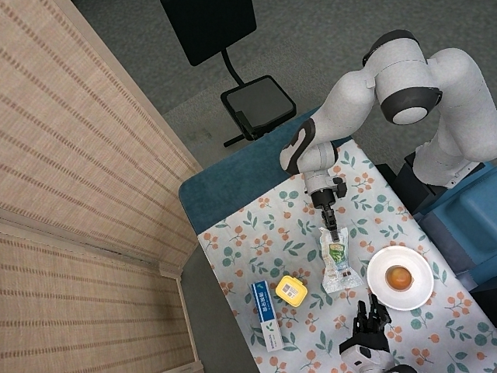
**width of the amber jelly at 397,278?**
3.3 inches

**camera to the amber jelly at 397,278 distance pls**
43.5 inches

**I want to know how far the office chair at 251,116 is from the camera.**
69.2 inches

**Tell me the distance between the camera and the white round plate at 374,268.**
46.1 inches

